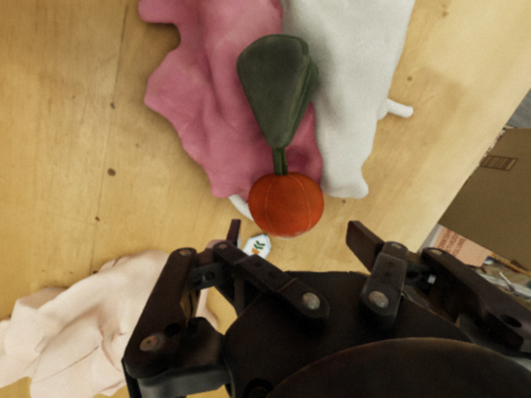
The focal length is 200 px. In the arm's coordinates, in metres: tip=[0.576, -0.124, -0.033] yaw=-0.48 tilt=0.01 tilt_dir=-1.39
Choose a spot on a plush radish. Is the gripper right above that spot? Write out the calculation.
Plush radish: at (281, 80)
Spot straight below the gripper: (288, 215)
Error right in the image ≈ -0.013 m
Error up in the image ≈ 0.113 m
Image right, in the arm's axes = (cos(yaw), sin(yaw)) = (cos(-0.48), sin(-0.48)) = (0.887, -0.462)
Image up, in the arm's axes = (-sin(yaw), cos(yaw)) = (0.462, 0.887)
Move = error right · image right + error up · image up = -0.013 · (0.887, -0.462) + 0.113 · (0.462, 0.887) = (0.041, 0.106) m
Goal = tip + move = (0.576, -0.124) + (0.041, 0.106) = (0.617, -0.018) m
Length of the move = √(0.041² + 0.106²) = 0.114 m
Lined up (within 0.02 m)? 0.114 ≥ 0.02, so no
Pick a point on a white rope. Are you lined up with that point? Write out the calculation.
White rope: at (407, 112)
Spot straight below the gripper: (288, 215)
Error right in the image ≈ 0.145 m
Error up in the image ≈ 0.101 m
Image right, in the arm's axes = (cos(yaw), sin(yaw)) = (cos(-0.48), sin(-0.48)) = (0.887, -0.462)
Image up, in the arm's axes = (-sin(yaw), cos(yaw)) = (0.462, 0.887)
Move = error right · image right + error up · image up = 0.145 · (0.887, -0.462) + 0.101 · (0.462, 0.887) = (0.175, 0.023) m
Goal = tip + move = (0.576, -0.124) + (0.175, 0.023) = (0.751, -0.101) m
Length of the move = √(0.175² + 0.023²) = 0.177 m
Lined up (within 0.02 m)? 0.177 ≥ 0.02, so no
